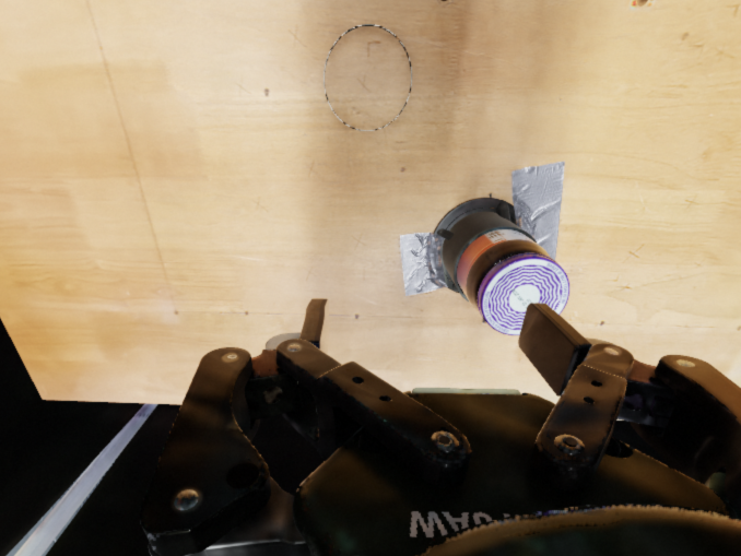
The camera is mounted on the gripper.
Prompt: How far is the dark grey jar holder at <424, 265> in front of your fingers, counting only the gripper's forward direction in meters?
Response: For the fingertips to be even with the dark grey jar holder, the arm must advance 0.232 m.

Prompt: How far is the point at <378, 149> from the end effector fingertips in meters?
Response: The point at <378, 149> is located 0.244 m from the end effector's fingertips.

Prompt: I need to center on the dark grey jar holder. Shift left or right?
Response: Relative to my fingers, the dark grey jar holder is on my right.

